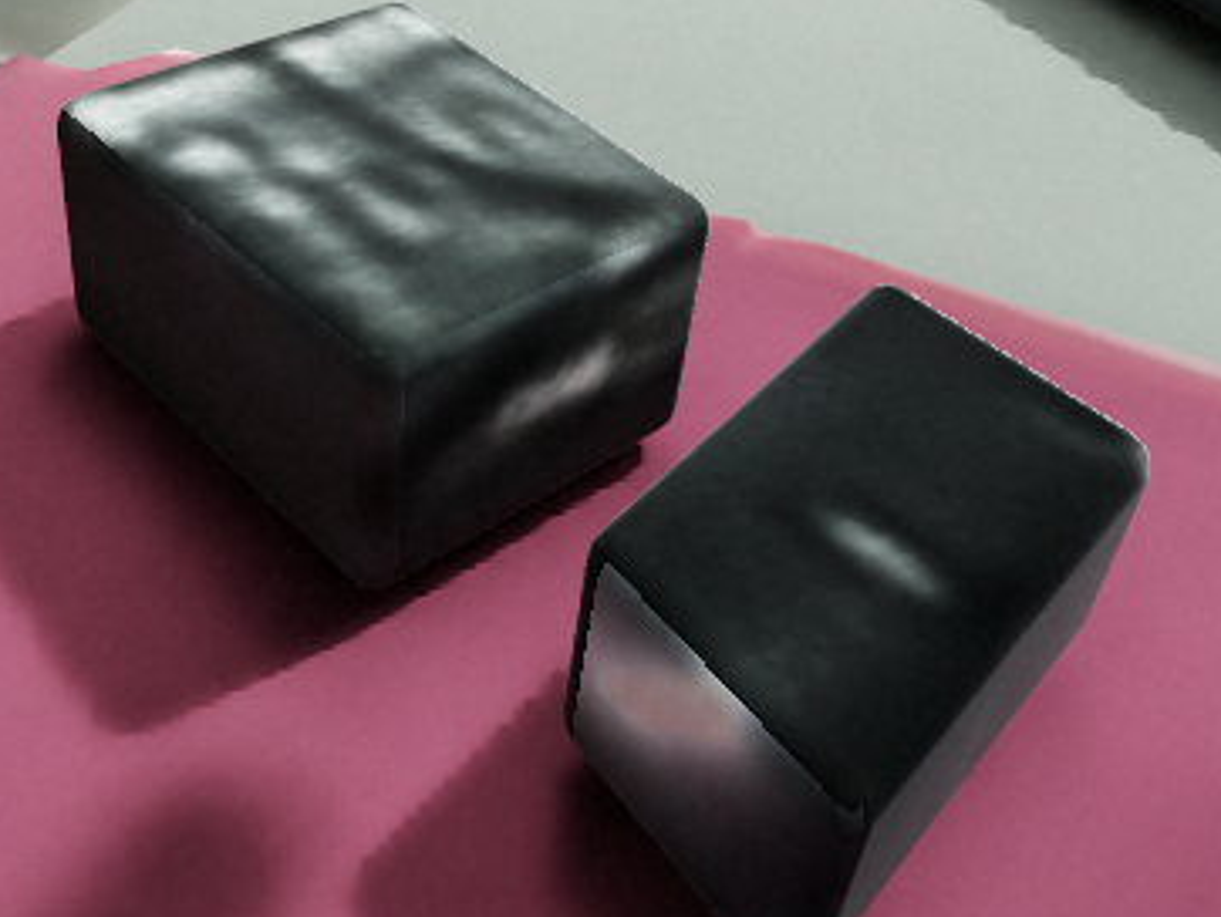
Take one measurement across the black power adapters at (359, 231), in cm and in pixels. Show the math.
True span ≈ 7.0 cm
Opposite edges: (183, 64), (601, 461)
Apparent span = √((601 − 183)² + (461 − 64)²) = 576 px
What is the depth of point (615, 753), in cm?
15.0
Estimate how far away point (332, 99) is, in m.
0.194
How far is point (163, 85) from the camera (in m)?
0.194
